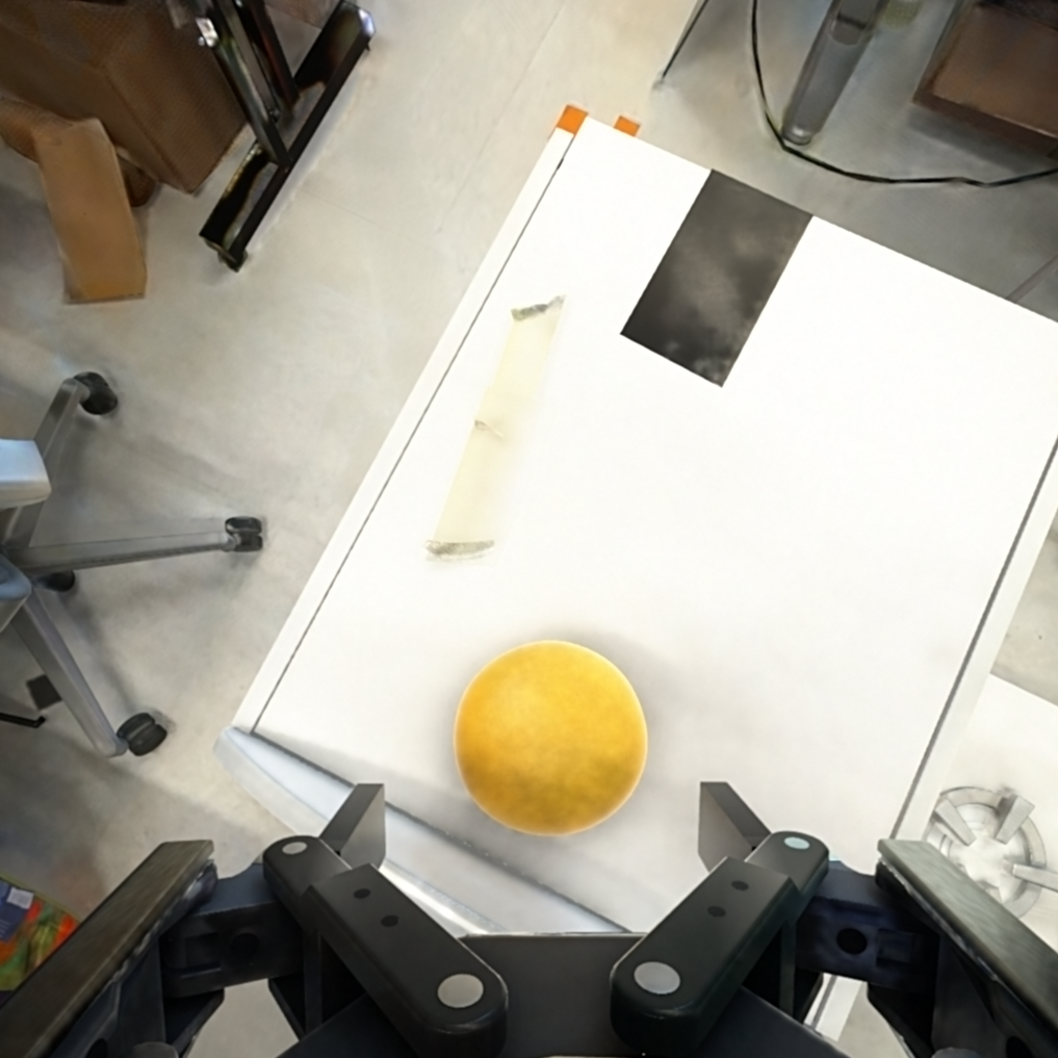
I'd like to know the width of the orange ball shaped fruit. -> The orange ball shaped fruit has a width of 6.0 centimeters.
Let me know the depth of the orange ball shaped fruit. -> Relative to the camera, the orange ball shaped fruit sits at a depth of 16.8 centimeters.
